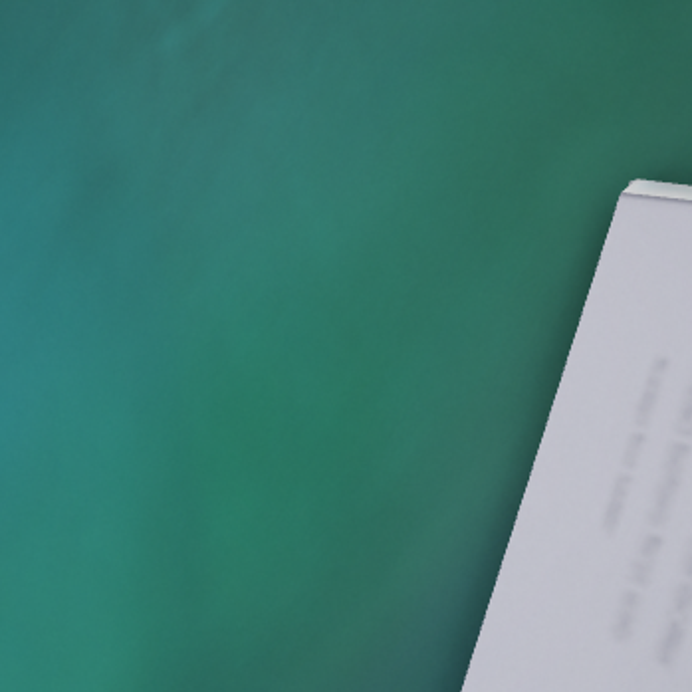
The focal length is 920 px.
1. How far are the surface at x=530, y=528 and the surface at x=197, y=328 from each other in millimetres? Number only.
78
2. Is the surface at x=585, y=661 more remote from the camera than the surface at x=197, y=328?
no
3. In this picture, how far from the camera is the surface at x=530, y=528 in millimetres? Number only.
139
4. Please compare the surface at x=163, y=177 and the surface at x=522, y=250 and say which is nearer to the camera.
surface at x=522, y=250
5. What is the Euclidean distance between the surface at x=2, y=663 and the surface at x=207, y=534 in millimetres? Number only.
51
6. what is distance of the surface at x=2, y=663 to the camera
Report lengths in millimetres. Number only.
172
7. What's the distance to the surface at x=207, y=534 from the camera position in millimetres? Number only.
165
